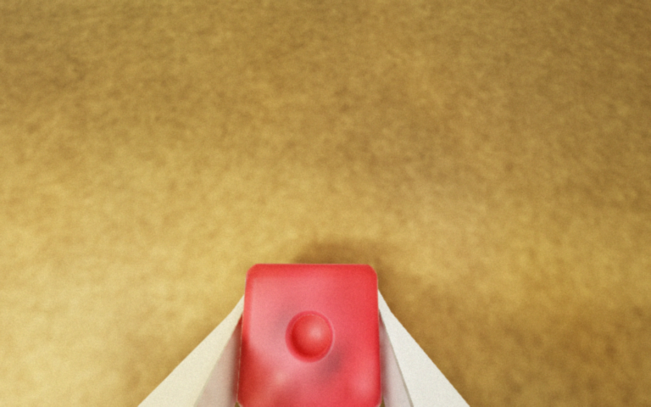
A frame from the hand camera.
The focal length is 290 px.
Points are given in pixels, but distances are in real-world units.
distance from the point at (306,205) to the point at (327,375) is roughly 7.0 centimetres
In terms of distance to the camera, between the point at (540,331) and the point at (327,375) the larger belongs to the point at (540,331).
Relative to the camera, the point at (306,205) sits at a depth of 12.4 centimetres.
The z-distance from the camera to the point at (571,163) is 13.3 centimetres.
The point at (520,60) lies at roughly 15.0 centimetres from the camera.
